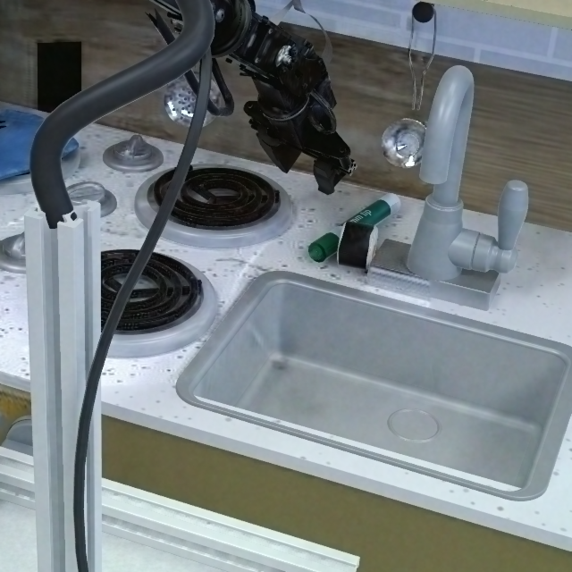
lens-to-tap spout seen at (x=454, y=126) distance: 904mm
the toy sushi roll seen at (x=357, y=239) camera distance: 1036mm
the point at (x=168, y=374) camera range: 921mm
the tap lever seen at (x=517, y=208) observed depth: 981mm
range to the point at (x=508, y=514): 822mm
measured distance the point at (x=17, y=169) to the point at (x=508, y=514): 529mm
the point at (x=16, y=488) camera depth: 728mm
